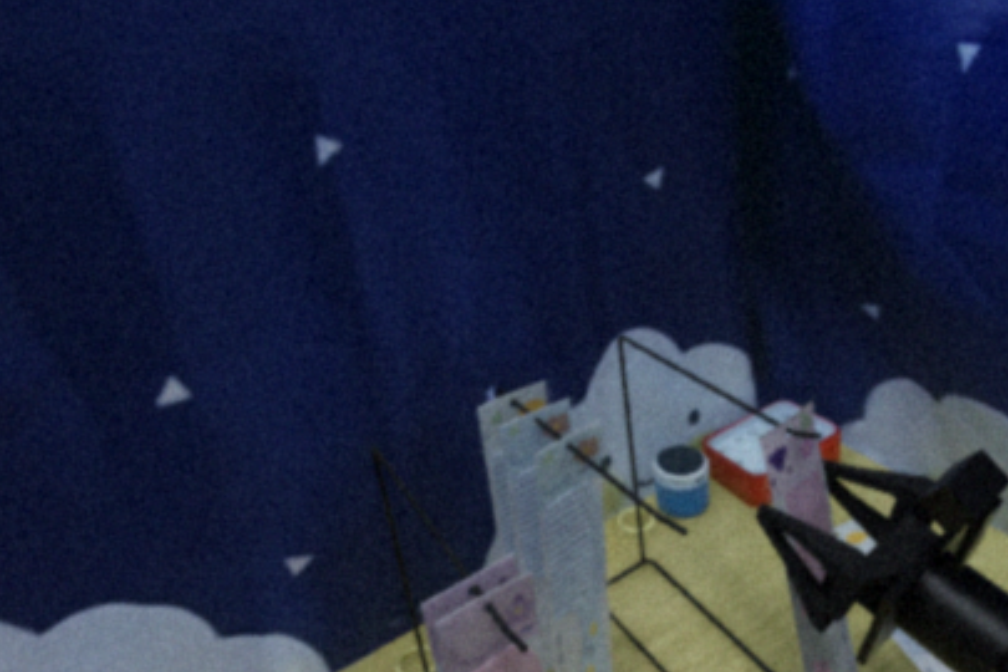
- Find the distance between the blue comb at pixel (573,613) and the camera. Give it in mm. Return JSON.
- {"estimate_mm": 588}
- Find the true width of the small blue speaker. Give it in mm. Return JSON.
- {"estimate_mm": 58}
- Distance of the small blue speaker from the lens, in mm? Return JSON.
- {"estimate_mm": 837}
